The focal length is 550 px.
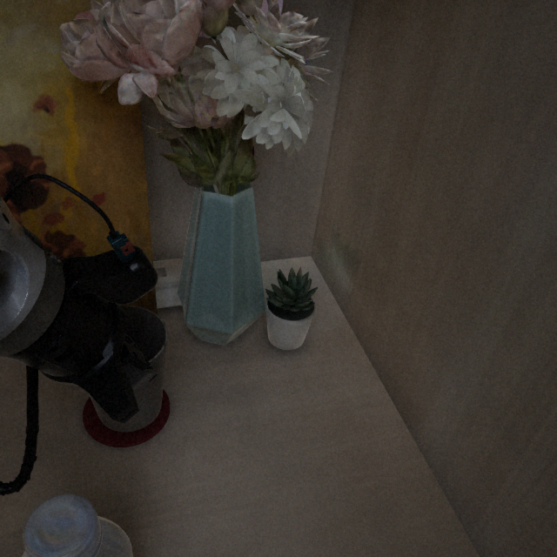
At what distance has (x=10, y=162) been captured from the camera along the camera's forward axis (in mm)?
532

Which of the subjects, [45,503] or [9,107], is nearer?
[45,503]

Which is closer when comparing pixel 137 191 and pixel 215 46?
pixel 215 46

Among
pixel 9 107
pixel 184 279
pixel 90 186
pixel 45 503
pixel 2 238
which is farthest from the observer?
pixel 184 279

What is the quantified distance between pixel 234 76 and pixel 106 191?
212 millimetres

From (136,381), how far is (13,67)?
0.30m

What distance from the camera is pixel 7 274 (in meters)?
0.32

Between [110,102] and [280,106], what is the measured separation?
0.613ft

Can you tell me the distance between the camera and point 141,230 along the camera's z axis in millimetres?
604

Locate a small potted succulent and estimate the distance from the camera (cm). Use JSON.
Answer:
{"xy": [286, 305], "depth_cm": 64.8}

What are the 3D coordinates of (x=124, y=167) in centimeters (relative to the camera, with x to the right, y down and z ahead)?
(-15.8, -11.4, 56.6)

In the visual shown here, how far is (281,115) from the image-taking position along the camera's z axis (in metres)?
0.45

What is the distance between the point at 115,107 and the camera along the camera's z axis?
0.54 metres

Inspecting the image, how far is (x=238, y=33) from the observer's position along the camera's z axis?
44.5cm

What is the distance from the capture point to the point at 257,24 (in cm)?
46.6

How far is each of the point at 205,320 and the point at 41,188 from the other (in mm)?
220

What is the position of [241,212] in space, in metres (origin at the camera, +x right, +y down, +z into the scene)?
(-0.038, -0.067, 0.564)

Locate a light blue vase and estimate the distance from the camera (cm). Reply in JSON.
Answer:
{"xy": [226, 309], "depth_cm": 61.2}

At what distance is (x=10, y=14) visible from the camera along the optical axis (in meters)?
0.48
